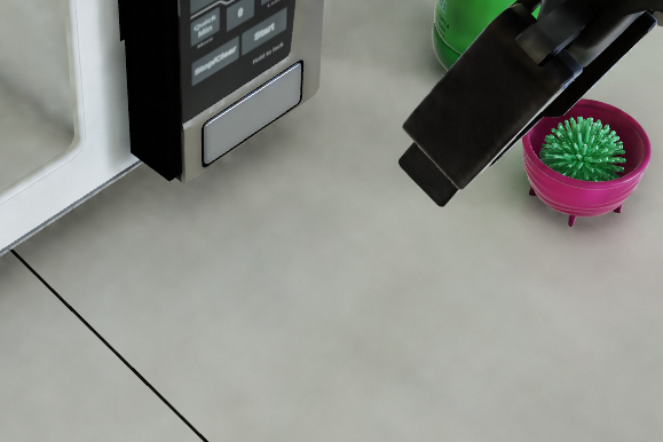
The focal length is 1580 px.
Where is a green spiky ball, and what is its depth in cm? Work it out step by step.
Position in the image: (590, 144)
Endpoints: (541, 144), (623, 153)
Size in pixels = √((623 − 541)² + (153 − 144)²) = 82 px
Physical size ≈ 3.8 cm
Depth = focal length × physical size ÷ size in pixels = 1580 × 3.8 ÷ 82 = 73.2 cm
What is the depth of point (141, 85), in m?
0.682
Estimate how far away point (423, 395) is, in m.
0.659
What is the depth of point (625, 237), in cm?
73.3
